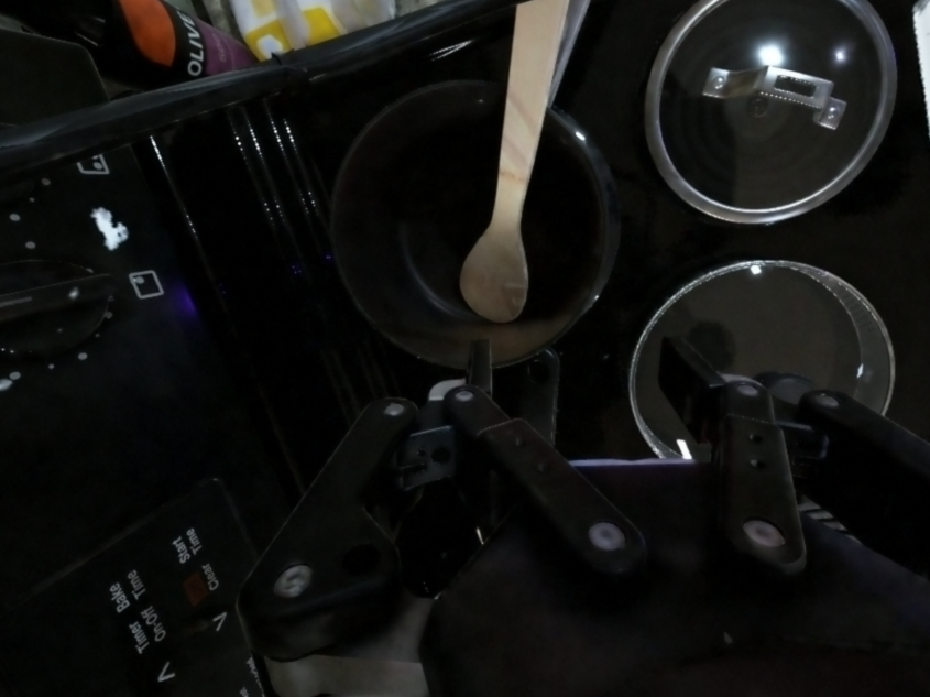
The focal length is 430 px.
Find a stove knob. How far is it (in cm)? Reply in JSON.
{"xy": [0, 317], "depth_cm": 17.8}
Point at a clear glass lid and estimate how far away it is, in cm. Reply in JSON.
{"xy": [770, 74], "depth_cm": 28.4}
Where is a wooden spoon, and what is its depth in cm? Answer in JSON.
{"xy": [504, 265], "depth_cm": 33.4}
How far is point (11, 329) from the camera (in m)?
0.191
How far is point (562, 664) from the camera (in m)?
0.057
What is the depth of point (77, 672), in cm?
19.3
